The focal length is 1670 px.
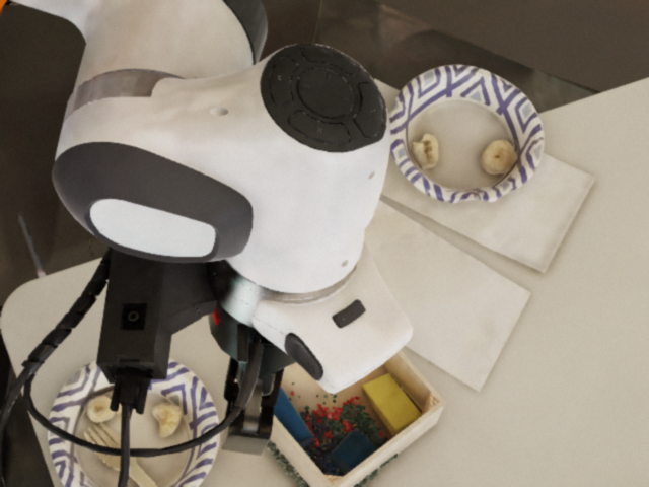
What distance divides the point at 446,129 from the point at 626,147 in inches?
7.13

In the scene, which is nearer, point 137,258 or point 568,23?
point 137,258

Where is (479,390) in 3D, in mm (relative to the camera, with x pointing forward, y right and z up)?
(1552, 143, -136)

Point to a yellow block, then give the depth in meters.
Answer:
(398, 415), 1.507 meters

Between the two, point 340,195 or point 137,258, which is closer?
point 340,195

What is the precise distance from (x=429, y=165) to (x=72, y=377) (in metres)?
0.405

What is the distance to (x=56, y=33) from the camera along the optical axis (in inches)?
98.56

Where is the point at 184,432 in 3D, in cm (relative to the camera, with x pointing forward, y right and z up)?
(151.2, -12.7, -17.1)

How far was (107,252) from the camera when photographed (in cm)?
101.7

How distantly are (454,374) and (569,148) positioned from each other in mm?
271

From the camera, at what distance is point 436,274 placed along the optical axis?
62.86 inches

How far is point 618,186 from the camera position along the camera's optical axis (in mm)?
1653

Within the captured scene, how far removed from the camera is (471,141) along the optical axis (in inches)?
65.22

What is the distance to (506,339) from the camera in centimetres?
157.4

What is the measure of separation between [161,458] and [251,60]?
0.626 metres

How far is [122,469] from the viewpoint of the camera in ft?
3.149

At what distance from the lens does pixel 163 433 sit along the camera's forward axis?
4.927 ft

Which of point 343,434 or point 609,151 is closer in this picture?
point 343,434
